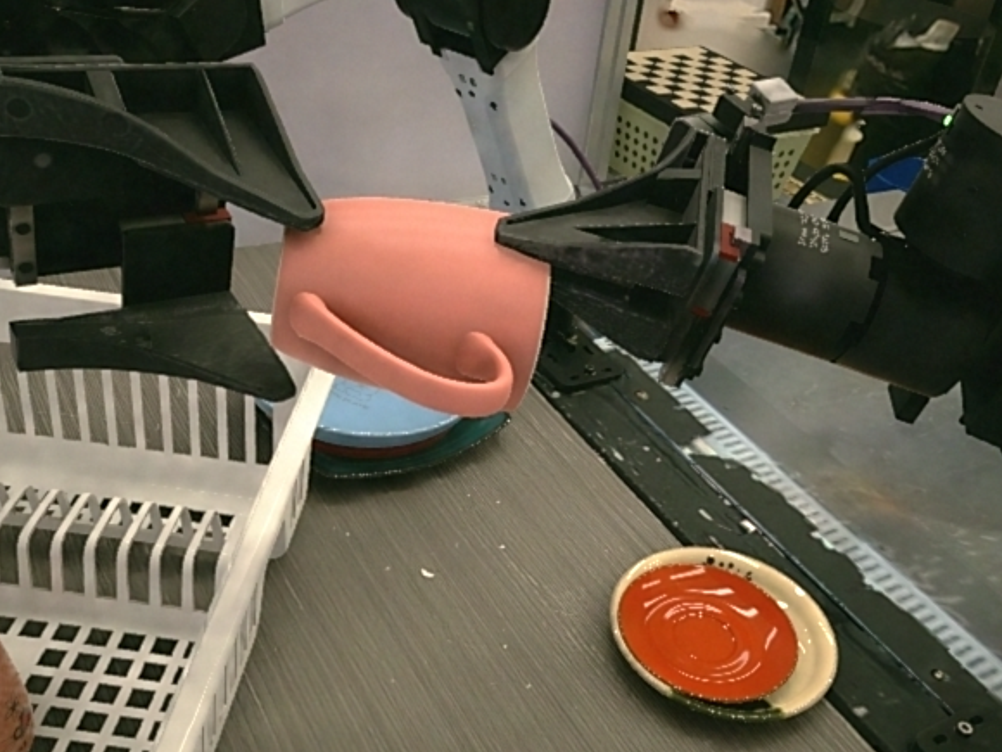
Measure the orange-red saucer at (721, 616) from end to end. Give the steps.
Actual size ≈ 12.0 cm
Edge pixels: (624, 591), (791, 674)
Size in the image = √((791 - 624)² + (674 - 591)²) = 186 px
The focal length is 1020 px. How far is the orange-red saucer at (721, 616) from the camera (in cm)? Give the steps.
Depth = focal length · actual size / size in the image = 1020 · 12.0 / 186 = 65.8 cm
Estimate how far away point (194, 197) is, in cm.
46.1
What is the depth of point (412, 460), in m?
0.788
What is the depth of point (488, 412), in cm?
37.3
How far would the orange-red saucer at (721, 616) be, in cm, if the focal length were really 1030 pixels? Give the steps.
Depth = focal length · actual size / size in the image = 1030 · 12.0 / 186 = 66.5 cm
